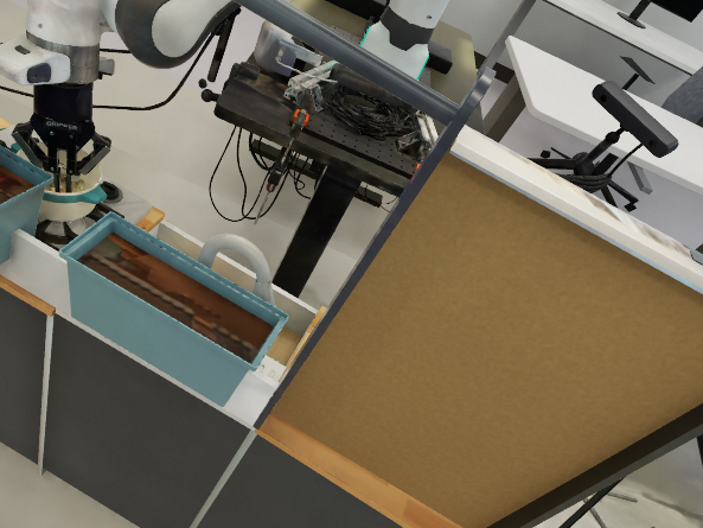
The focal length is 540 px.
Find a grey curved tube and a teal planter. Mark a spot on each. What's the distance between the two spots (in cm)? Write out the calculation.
Grey curved tube: pixel (228, 240), depth ≈ 64.9 cm
Teal planter: pixel (187, 312), depth ≈ 64.1 cm
Gap in the image plane ≈ 9.9 cm
Depth gap = 64.9 - 64.1 = 0.8 cm
Straight-line distance = sqrt(gap in the image plane^2 + depth gap^2) = sqrt(9.9^2 + 0.8^2) = 9.9 cm
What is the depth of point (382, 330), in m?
0.591
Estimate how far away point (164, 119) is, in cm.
220.2
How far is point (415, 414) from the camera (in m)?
0.651
